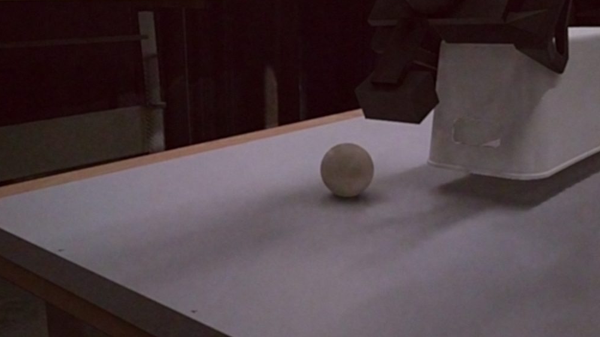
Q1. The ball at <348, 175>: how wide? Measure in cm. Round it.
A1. 4

